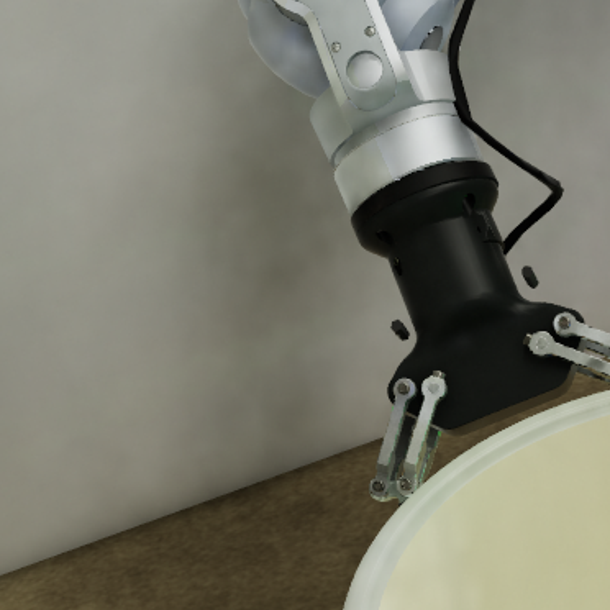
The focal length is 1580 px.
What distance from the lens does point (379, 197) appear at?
2.372 feet

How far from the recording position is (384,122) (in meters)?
0.725

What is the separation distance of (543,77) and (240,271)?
22.0cm

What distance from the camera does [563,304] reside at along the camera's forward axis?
3.486ft

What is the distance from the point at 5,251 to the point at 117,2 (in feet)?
0.514

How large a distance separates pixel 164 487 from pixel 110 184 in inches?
8.48

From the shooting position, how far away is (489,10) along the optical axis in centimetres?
95.0

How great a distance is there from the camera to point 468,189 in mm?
721

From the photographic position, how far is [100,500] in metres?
1.004

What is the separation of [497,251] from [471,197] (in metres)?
0.027

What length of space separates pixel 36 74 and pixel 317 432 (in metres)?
0.311

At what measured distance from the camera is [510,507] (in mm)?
598

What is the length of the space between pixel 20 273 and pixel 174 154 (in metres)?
0.113

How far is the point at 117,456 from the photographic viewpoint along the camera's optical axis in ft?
3.262

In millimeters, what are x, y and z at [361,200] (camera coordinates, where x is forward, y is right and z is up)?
(733, 26, 48)

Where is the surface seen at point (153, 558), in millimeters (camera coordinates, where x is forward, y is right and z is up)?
(992, -96, -160)

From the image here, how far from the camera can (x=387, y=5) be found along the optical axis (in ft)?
2.424

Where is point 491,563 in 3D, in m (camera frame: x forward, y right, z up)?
(0.600, 0.070, -0.098)
